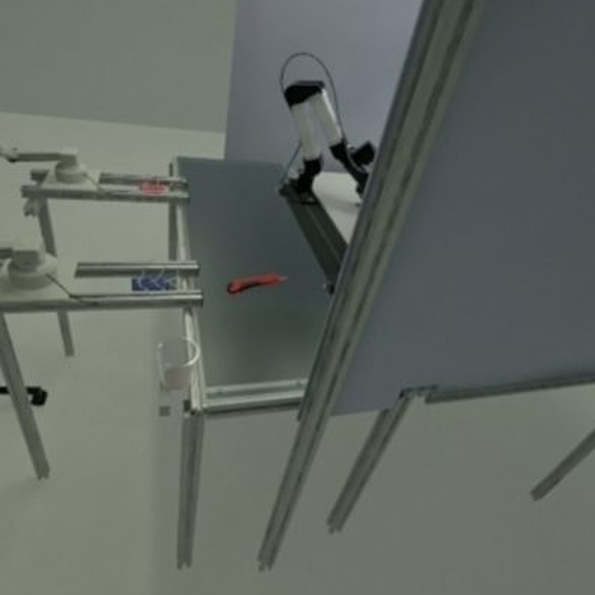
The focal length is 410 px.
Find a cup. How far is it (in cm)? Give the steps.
Location: (173, 368)
Endpoints: (177, 336), (177, 390)
Apparent size = 390 - 336 = 54 px
Real size ≈ 10.0 cm
Distance from the camera = focal length × real size / apparent size = 410 × 10.0 / 54 = 75.9 cm
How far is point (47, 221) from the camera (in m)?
1.354
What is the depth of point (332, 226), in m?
1.432
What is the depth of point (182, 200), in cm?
136.9
